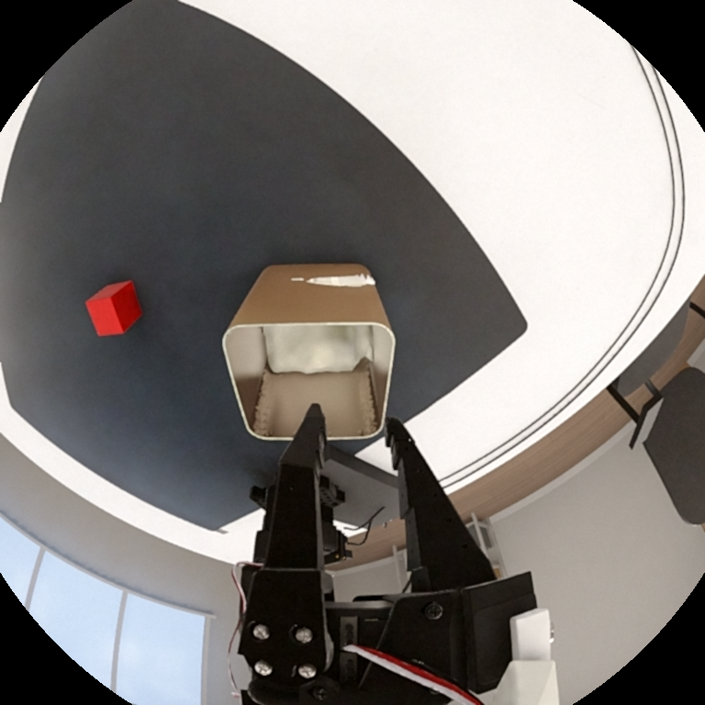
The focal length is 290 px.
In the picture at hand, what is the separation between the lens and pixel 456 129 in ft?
0.43

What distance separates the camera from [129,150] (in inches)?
4.54

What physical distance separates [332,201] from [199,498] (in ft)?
1.46

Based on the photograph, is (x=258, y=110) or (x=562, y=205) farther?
(x=562, y=205)

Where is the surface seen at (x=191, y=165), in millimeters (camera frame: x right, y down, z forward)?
(-101, -117, 132)

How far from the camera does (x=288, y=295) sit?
0.14m

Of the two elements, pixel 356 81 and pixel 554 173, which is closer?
pixel 356 81

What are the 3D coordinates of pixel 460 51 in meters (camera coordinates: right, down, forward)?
(0.068, -0.188, 0.098)

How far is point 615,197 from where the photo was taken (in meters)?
0.15

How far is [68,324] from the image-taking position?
0.592 ft

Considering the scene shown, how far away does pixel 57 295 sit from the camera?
162mm

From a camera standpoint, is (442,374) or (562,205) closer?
(562,205)

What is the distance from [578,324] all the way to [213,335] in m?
0.34

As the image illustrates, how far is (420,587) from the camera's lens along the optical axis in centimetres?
6.3

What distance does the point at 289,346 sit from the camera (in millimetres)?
204

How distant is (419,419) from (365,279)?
17.1 centimetres

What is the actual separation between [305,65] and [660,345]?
4.209ft
